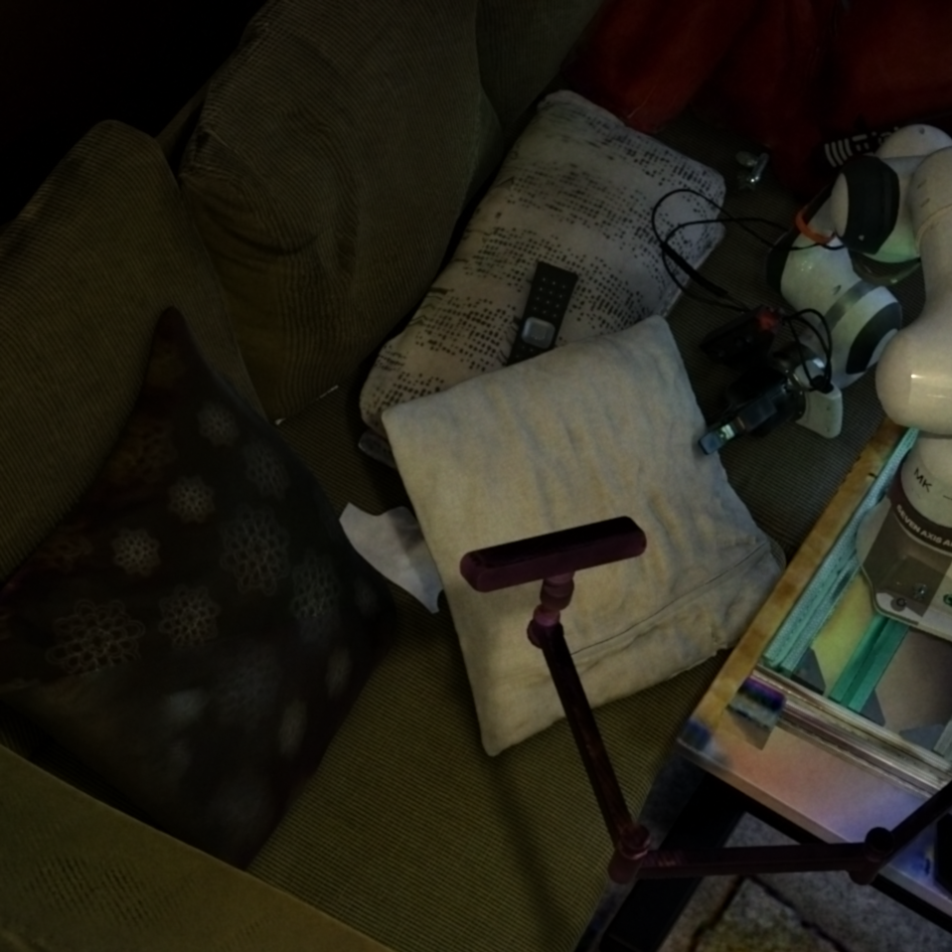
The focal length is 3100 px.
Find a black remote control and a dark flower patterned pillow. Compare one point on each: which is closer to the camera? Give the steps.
Black remote control: pixel (551, 280), depth ≈ 367.7 cm
Dark flower patterned pillow: pixel (238, 653), depth ≈ 331.9 cm
Comparison: 331.9 < 367.7
Closer to the camera: dark flower patterned pillow
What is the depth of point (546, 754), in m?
3.533
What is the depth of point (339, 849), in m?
3.436
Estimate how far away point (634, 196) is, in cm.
379.7
